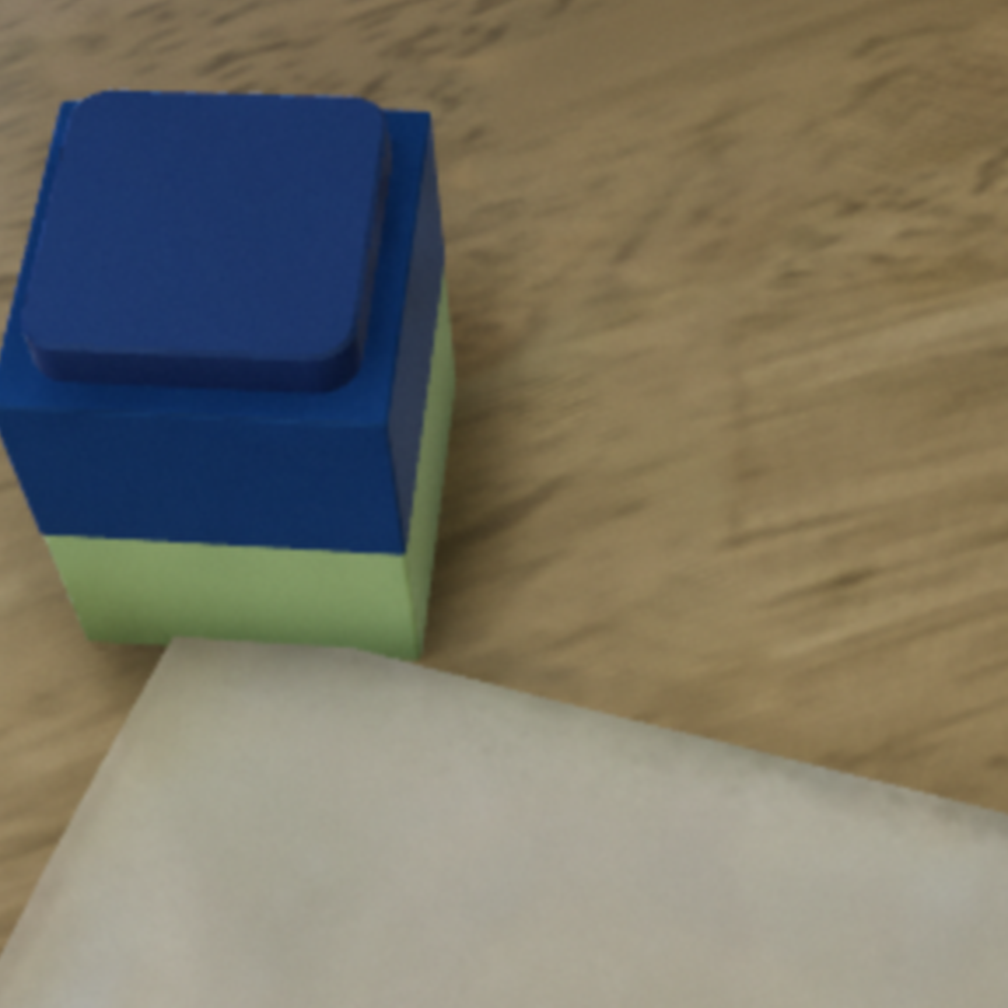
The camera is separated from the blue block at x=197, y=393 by 0.176 meters.
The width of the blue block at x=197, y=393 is 0.035 meters.
